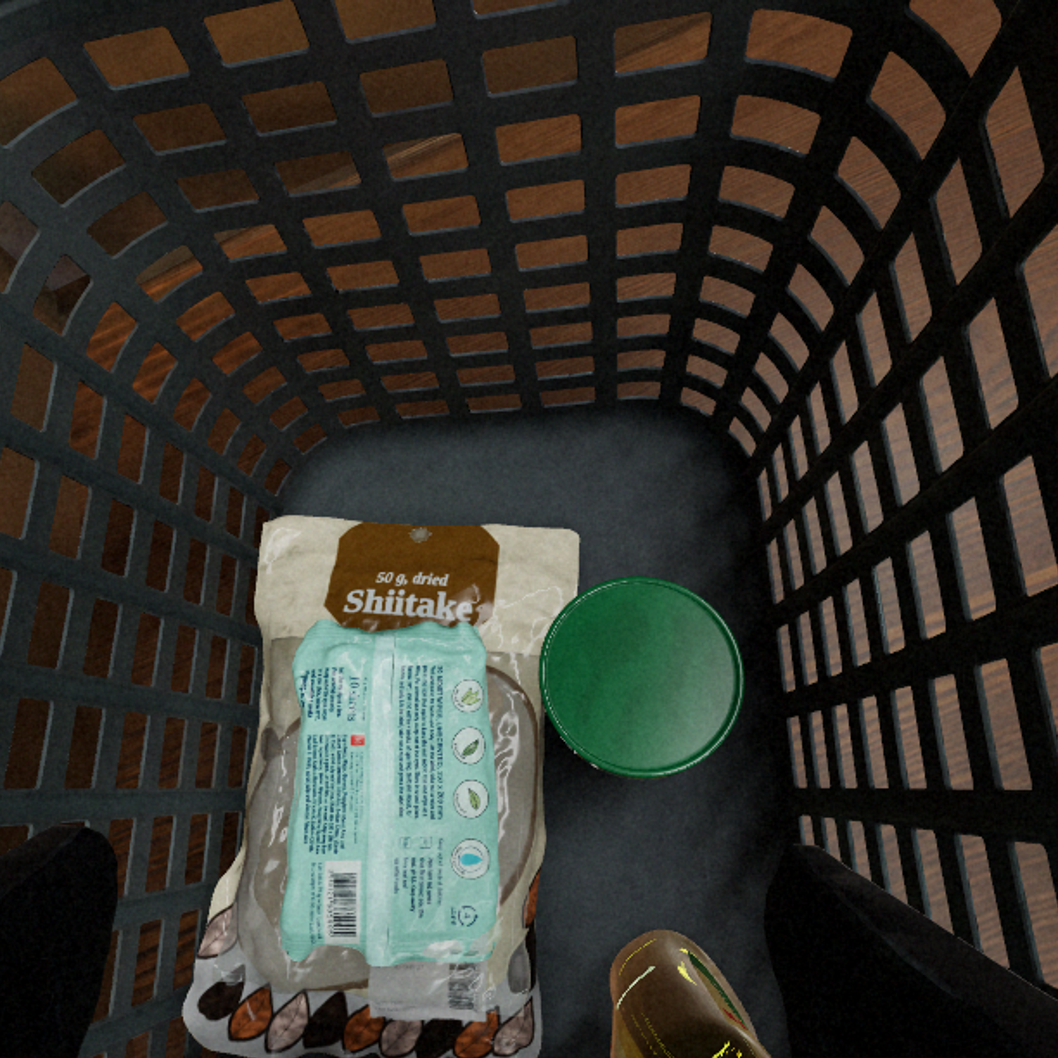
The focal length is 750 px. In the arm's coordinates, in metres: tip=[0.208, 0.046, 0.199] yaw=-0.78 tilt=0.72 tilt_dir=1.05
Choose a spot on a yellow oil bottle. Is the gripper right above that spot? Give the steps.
Yellow oil bottle: pixel (657, 1010)
Spot straight below the gripper: (566, 811)
Gap right in the picture: about 0.029 m
Gap up in the picture: about -0.048 m
Picture right, in the arm's axes = (cos(yaw), sin(yaw)) = (cos(-0.78), sin(-0.78)) = (0.711, -0.703)
Picture up, in the arm's axes = (-sin(yaw), cos(yaw)) = (0.703, 0.711)
Move = gap right * picture right + gap up * picture up = 0.029 * (0.711, -0.703) + (-0.048) * (0.703, 0.711) = (-0.013, -0.055) m
New position = tip + move = (0.208, 0.046) + (-0.013, -0.055) = (0.195, -0.009) m
Length of the move = sqrt((-0.013)^2 + (-0.055)^2) = 0.057 m
Lined up (within 0.02 m)? 0.057 >= 0.02, so no
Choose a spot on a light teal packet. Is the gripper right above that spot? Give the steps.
Light teal packet: pixel (407, 721)
Spot straight below the gripper: (566, 811)
Gap right in the picture: about -0.056 m
Gap up in the picture: about 0.035 m
Picture right, in the arm's axes = (cos(yaw), sin(yaw)) = (cos(-0.78), sin(-0.78)) = (0.711, -0.703)
Picture up, in the arm's axes = (-sin(yaw), cos(yaw)) = (0.703, 0.711)
Move = gap right * picture right + gap up * picture up = -0.056 * (0.711, -0.703) + 0.035 * (0.703, 0.711) = (-0.015, 0.064) m
New position = tip + move = (0.208, 0.046) + (-0.015, 0.064) = (0.193, 0.110) m
Length of the move = sqrt((-0.015)^2 + 0.064^2) = 0.066 m
Lined up (within 0.02 m)? 0.066 >= 0.02, so no
